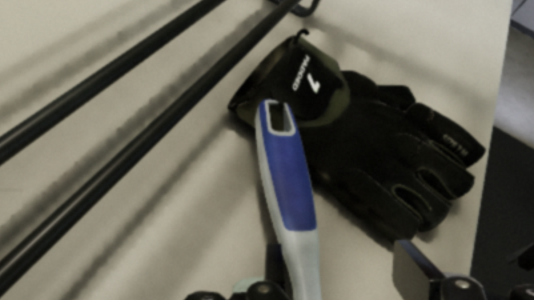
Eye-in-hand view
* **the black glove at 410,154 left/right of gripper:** right
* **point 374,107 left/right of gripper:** right
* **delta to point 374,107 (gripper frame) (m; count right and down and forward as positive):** (+0.048, -0.064, +0.123)
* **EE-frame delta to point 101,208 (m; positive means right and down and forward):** (-0.120, -0.015, +0.027)
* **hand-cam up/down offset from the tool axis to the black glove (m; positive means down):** -0.036
